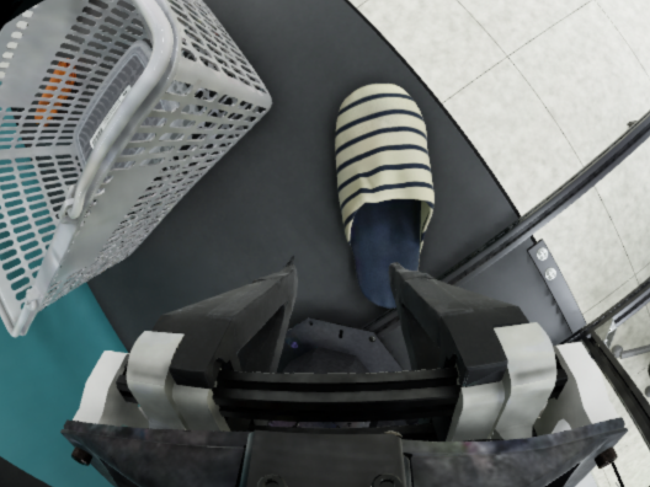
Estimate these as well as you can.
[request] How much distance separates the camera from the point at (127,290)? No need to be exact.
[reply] ~57cm.
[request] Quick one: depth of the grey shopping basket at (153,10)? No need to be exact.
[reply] ~15cm.
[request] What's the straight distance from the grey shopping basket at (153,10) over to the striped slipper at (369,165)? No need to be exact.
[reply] ~24cm.
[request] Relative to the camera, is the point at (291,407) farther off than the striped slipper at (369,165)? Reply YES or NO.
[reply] NO.
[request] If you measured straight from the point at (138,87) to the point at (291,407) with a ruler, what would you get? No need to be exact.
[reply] ~18cm.
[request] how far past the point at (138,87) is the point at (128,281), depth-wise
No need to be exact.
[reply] ~40cm.
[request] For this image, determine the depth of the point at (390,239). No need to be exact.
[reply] ~39cm.
